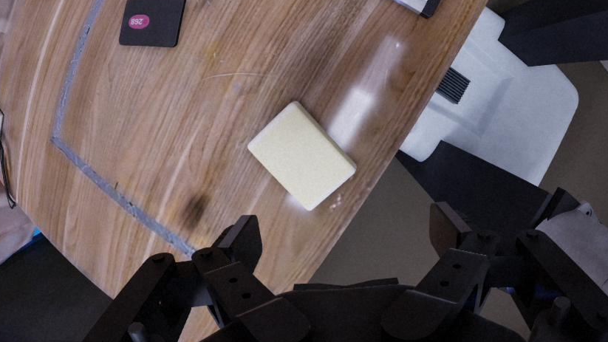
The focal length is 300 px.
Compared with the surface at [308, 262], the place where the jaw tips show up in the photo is higher.
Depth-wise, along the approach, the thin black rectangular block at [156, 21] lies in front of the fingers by 18.6 centimeters.
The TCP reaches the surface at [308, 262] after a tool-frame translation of 4.3 centimeters to the left, 14.4 centimeters down and 19.3 centimeters forward.
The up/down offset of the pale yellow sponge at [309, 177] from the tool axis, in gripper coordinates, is 2.5 centimeters down.
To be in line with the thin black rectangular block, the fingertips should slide 22.9 centimeters to the left.
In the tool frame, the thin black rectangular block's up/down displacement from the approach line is 16.4 centimeters up.
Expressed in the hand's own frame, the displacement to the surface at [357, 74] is 1.8 centimeters to the right, 8.6 centimeters up and 19.3 centimeters forward.
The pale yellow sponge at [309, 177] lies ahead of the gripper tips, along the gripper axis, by 17.5 centimeters.
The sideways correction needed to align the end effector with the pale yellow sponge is 3.5 centimeters to the left.
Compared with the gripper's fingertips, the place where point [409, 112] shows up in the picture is higher.
